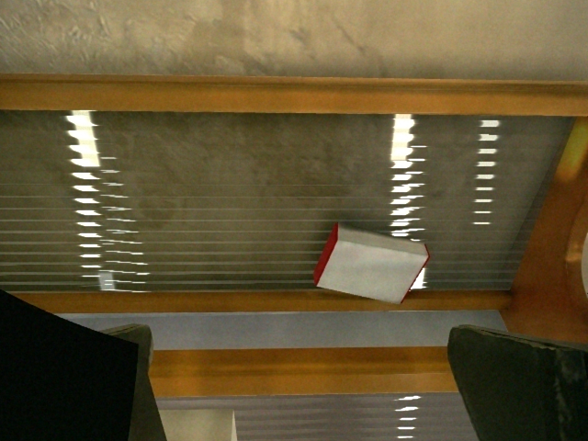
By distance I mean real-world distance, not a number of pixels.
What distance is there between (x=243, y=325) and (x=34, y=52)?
281 mm

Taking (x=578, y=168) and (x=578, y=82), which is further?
(x=578, y=168)

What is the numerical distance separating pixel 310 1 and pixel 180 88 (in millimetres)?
80

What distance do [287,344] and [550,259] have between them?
0.228m

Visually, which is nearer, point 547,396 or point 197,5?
point 547,396

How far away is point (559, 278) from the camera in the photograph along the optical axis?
28.9cm

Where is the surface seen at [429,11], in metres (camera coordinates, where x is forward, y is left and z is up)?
(0.234, -0.071, 0.109)

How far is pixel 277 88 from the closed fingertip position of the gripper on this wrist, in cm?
13.8

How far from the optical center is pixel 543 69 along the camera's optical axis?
0.257m

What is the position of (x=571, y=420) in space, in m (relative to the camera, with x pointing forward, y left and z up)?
(0.076, -0.047, -0.034)

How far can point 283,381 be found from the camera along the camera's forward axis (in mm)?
160

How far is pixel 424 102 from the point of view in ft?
0.771

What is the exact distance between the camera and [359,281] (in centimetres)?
31.8

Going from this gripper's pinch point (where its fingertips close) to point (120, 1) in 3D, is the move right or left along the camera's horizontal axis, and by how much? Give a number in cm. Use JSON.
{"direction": "left", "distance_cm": 9.0}

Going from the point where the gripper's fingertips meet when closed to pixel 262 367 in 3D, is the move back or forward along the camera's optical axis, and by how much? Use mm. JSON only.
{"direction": "forward", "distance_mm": 31}

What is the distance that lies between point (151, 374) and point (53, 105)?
153 mm

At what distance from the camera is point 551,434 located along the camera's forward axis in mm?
81

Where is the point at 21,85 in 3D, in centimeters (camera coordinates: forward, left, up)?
(22.2, 13.5, 6.7)

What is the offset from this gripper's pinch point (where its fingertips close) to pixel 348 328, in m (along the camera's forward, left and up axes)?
(0.298, -0.050, -0.075)

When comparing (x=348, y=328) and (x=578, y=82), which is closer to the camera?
(x=578, y=82)

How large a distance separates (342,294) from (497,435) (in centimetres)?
24.0

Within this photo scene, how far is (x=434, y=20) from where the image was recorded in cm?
23.8

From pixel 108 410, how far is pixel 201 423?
178 millimetres

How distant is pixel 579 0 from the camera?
0.233 metres

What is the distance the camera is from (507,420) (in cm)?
9.7

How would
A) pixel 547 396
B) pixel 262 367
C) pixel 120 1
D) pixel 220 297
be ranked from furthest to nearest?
pixel 220 297 → pixel 120 1 → pixel 262 367 → pixel 547 396

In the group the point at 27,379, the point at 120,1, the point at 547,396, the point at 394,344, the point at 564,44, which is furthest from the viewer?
the point at 394,344
